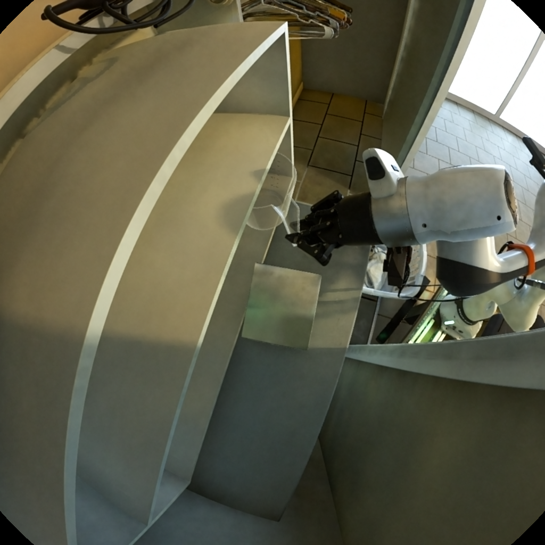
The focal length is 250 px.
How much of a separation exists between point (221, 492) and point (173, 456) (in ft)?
0.424

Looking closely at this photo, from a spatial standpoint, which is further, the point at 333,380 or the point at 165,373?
the point at 333,380

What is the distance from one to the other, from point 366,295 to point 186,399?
109.6 cm

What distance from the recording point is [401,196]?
0.247 metres

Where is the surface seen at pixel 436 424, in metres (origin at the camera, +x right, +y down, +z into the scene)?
(0.238, 0.221, 0.259)

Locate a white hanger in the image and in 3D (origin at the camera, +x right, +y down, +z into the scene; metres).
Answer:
(329, 35), at (0.178, -0.736, 0.511)

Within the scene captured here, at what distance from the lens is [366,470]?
0.395 m

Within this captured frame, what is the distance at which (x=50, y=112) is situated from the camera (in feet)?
0.744

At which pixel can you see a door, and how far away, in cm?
(423, 46), 61.0 cm

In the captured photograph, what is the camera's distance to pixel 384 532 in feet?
0.688

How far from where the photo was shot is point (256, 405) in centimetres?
43.7

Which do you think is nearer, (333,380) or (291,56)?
(333,380)

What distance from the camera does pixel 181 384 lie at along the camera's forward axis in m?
0.275

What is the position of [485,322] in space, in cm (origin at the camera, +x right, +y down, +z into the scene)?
(95.2, 22.5, 81.3)

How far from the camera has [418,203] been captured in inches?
9.17

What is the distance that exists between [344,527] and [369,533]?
13.1cm

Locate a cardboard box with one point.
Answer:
(277, 306)

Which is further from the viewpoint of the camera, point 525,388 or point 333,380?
point 333,380

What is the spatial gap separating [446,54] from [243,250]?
35.89 inches

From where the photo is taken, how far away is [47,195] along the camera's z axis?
0.156 m
